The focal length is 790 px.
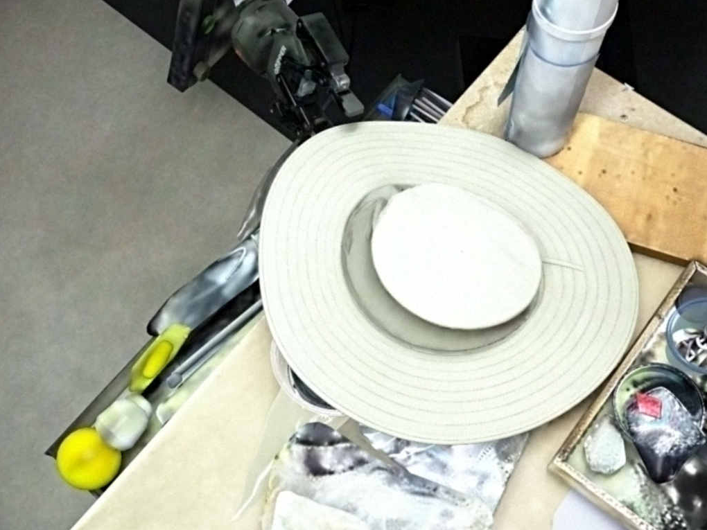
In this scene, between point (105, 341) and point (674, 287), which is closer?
point (674, 287)

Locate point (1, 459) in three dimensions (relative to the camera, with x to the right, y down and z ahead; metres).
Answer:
(-0.748, 0.413, 1.678)

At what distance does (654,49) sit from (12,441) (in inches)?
70.16

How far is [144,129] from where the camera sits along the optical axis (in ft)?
6.445

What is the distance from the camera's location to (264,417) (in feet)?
2.543

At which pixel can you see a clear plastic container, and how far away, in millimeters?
(280, 368), 740 millimeters

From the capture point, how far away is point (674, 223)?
818 millimetres

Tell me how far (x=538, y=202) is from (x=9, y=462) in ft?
4.414

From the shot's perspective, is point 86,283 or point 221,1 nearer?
point 221,1

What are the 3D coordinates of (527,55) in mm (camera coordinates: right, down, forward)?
(160, -192, 727)

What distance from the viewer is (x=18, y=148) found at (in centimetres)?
195.4

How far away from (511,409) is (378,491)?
0.470 ft

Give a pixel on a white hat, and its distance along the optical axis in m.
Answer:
(403, 216), 0.715 m

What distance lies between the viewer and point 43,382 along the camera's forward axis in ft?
5.696

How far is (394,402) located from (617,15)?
1.581 m

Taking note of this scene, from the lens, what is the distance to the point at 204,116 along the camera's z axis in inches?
77.69

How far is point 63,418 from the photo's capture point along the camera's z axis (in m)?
1.706

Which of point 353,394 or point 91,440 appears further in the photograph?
point 91,440

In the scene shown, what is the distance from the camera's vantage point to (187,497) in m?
0.748
